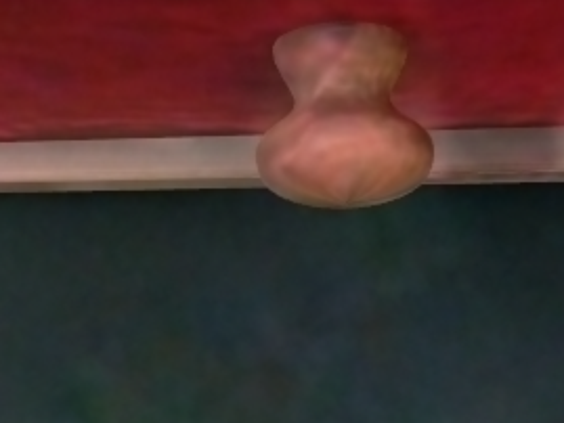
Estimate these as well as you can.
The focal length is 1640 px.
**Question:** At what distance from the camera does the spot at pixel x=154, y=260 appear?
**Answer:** About 10.6in

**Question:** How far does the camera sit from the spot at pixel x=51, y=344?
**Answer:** About 10.5in

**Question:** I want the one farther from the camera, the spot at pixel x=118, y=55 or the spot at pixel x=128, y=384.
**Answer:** The spot at pixel x=128, y=384

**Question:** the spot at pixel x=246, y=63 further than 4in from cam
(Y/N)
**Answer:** Y

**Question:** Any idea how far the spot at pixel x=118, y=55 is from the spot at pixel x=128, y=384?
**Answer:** About 2.5in

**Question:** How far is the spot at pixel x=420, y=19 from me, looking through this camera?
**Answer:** About 8.4in

